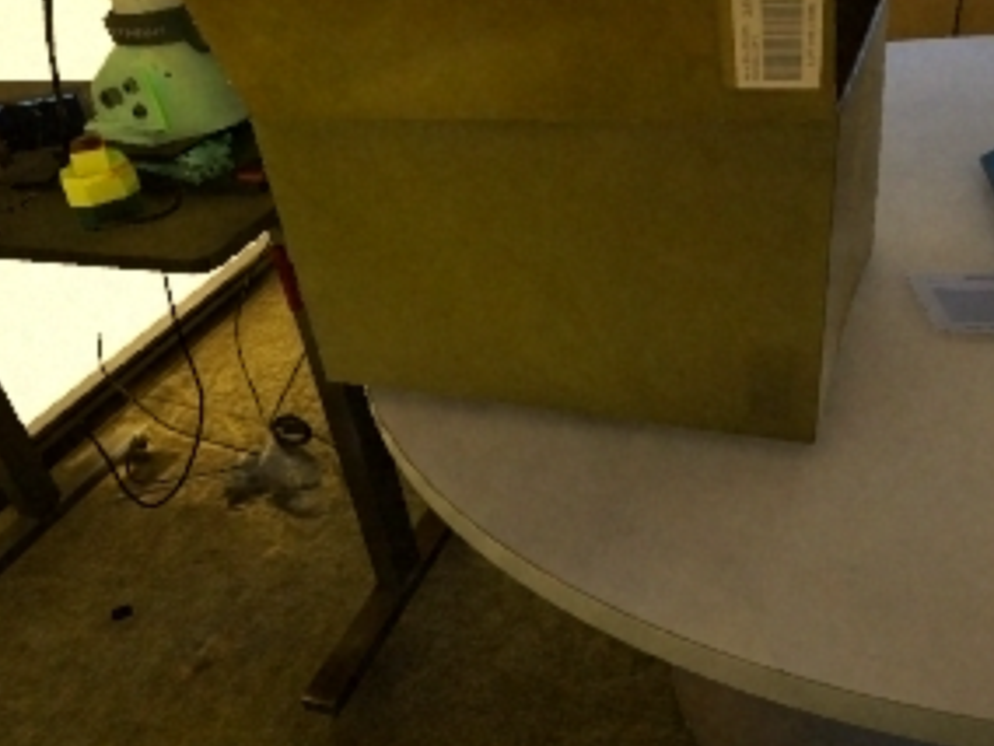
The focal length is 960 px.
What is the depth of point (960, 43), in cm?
152.0
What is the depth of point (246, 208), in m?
1.106
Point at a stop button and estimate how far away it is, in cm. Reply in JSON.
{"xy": [106, 194], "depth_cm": 108.0}
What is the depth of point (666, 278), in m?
0.736
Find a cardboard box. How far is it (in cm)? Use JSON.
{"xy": [582, 36], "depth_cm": 61.6}
